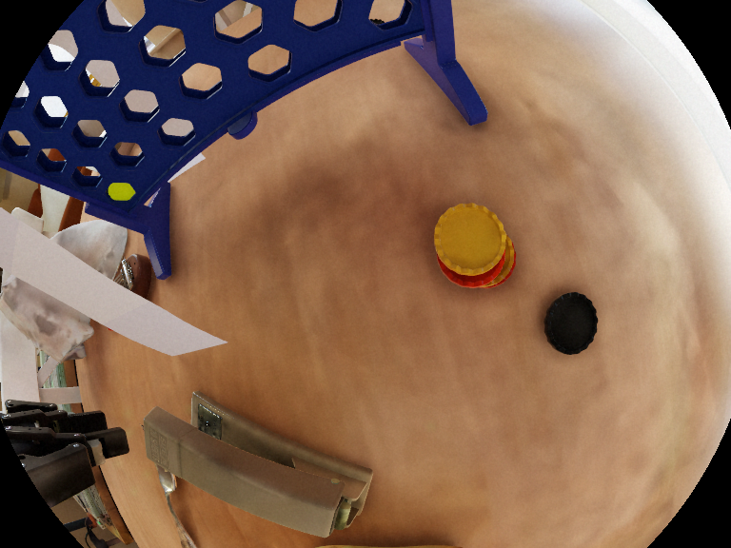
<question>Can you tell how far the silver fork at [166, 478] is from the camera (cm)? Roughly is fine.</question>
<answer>~16 cm</answer>
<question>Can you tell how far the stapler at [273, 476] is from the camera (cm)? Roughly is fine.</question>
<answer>~10 cm</answer>
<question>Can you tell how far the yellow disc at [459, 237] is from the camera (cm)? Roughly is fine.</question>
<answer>~11 cm</answer>
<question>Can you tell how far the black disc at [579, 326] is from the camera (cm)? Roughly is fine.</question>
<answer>~11 cm</answer>
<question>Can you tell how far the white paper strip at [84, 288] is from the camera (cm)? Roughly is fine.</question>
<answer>~9 cm</answer>
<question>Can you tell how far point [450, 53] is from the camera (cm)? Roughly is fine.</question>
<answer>~12 cm</answer>
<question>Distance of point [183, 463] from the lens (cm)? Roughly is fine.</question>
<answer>~10 cm</answer>
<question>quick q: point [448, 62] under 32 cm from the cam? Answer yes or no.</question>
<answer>yes</answer>
